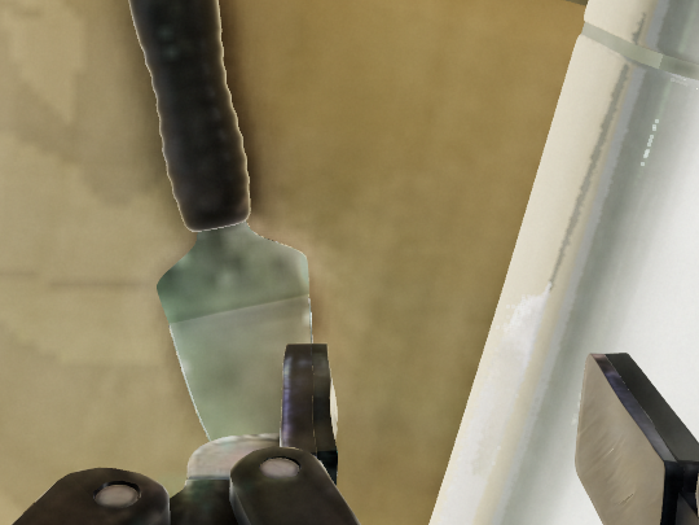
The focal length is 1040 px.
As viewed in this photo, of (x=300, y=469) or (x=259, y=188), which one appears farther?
(x=259, y=188)

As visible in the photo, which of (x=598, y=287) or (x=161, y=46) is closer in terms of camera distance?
(x=598, y=287)

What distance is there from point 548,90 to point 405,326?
0.106m

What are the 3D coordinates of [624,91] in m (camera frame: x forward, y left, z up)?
(0.210, -0.056, 0.035)

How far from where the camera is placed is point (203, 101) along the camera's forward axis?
0.349 metres

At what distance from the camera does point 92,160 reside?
0.380 metres

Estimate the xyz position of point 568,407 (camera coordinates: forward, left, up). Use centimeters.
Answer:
(22.5, -4.7, -3.1)

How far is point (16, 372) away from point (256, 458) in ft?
1.015

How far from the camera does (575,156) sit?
23.1cm

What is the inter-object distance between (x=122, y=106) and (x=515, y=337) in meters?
0.191

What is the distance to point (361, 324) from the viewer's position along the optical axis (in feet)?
1.342

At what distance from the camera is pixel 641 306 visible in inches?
8.51

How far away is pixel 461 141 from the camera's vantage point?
38.6cm

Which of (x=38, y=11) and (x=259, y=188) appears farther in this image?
(x=259, y=188)

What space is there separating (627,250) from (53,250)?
24.6 centimetres

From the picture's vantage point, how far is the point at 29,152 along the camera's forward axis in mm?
378

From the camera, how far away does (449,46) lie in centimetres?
37.3
